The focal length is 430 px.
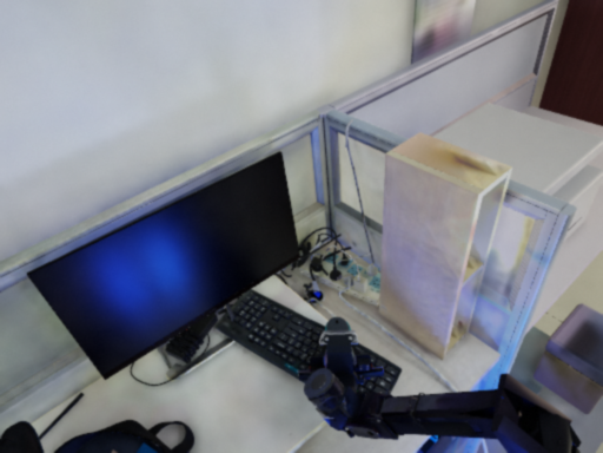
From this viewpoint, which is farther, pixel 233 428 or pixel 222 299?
pixel 222 299

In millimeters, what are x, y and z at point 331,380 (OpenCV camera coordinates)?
(51, 260, 722)

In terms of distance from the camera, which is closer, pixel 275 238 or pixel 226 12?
pixel 226 12

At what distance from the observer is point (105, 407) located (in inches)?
38.29

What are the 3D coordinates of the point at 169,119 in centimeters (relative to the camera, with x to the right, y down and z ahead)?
(-28.3, -22.8, 91.1)

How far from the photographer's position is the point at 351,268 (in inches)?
49.64

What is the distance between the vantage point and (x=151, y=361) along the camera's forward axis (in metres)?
1.055

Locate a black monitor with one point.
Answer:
(125, 283)

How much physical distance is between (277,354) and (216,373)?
15.4 cm

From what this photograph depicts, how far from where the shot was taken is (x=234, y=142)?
104.8cm

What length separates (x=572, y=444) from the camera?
22.44 inches

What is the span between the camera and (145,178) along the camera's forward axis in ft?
3.078

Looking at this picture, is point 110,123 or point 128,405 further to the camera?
point 128,405

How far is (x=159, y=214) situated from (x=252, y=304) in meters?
0.391

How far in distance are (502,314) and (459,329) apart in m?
0.132

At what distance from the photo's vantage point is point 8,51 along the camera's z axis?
682 millimetres

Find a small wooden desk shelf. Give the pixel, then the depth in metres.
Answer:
(448, 189), 0.765 metres

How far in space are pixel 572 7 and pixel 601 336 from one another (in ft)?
4.677

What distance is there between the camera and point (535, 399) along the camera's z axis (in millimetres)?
564
